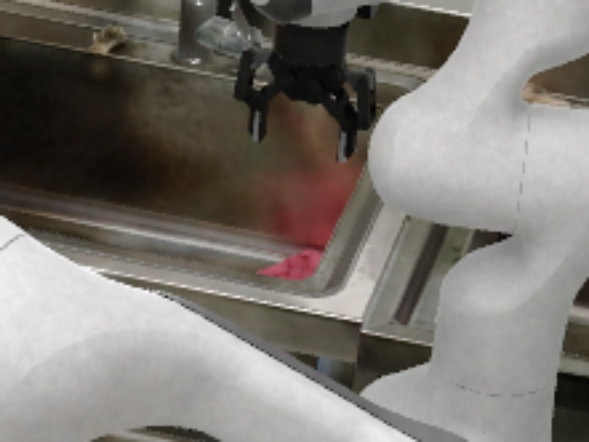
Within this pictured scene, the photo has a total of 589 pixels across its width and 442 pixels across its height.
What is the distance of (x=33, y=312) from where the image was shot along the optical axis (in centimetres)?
151.8

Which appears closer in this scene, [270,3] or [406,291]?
[270,3]

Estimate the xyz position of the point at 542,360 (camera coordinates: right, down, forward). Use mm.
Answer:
(211, 119, 2491)

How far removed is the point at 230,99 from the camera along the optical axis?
3.354 m

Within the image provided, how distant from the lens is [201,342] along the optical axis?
1581mm

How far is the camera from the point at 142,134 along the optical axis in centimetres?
340.4

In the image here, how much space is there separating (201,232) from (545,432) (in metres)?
0.971

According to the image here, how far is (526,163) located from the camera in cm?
239.2

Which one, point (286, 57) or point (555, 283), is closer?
point (555, 283)

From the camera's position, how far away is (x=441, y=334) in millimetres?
2507

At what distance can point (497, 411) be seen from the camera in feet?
8.210

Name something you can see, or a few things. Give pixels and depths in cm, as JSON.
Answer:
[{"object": "silver tap", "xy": [193, 27], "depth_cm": 333.7}]

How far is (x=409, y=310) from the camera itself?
293.9 centimetres

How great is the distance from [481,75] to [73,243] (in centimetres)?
72.3

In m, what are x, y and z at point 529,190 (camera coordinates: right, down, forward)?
(0.192, -0.025, 2.395)

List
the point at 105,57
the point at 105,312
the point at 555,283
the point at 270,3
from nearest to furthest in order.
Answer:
the point at 105,312, the point at 555,283, the point at 270,3, the point at 105,57

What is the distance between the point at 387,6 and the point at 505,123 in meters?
0.983

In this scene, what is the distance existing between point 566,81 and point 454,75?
95.4cm
